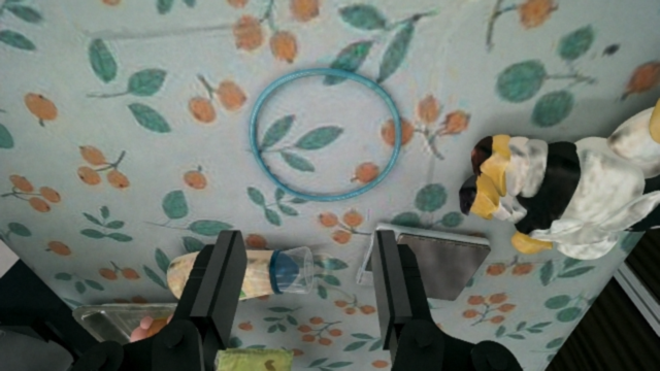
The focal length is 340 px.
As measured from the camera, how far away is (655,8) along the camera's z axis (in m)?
0.22

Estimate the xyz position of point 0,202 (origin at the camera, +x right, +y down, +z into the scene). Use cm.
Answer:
(-34.7, 1.8, 35.3)

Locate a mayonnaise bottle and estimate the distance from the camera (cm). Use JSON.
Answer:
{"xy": [266, 280], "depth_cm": 35.4}

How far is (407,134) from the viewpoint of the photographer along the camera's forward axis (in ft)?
0.95

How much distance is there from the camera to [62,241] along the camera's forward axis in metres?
0.39

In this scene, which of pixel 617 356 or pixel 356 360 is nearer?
pixel 356 360

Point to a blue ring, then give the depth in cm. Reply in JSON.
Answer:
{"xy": [253, 143], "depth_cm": 29.3}

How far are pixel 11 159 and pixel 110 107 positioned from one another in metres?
0.13

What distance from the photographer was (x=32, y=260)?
0.41 meters

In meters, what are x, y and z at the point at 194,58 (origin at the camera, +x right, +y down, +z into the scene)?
(-0.102, -0.096, 0.253)

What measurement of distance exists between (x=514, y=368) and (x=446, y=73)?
0.22 metres

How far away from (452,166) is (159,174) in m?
0.28

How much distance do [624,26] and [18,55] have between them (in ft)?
1.45

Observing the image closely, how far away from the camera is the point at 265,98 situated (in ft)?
0.88

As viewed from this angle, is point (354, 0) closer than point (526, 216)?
Yes

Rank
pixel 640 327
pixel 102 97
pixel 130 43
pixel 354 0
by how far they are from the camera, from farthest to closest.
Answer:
pixel 640 327, pixel 102 97, pixel 130 43, pixel 354 0

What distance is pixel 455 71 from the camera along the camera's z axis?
0.25 meters

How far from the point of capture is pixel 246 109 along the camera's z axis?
0.914ft

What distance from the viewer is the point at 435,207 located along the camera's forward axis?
13.35 inches
